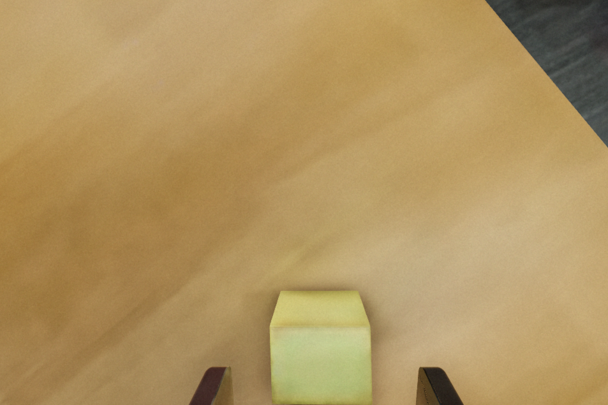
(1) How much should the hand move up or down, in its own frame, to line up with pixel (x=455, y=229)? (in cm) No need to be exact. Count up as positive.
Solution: 4
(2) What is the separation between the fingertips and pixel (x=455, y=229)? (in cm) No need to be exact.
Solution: 8
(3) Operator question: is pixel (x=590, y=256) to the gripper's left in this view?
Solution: nope
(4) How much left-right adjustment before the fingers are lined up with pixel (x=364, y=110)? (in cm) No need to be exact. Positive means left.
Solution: -2
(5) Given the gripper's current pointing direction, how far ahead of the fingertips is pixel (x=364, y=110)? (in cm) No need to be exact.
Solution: 5
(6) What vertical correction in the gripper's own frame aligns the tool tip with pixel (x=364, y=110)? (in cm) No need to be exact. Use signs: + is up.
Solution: 9
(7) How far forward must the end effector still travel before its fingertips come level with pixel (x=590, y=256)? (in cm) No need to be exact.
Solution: 4
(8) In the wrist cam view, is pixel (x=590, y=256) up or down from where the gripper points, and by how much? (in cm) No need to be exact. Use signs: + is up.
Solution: 3
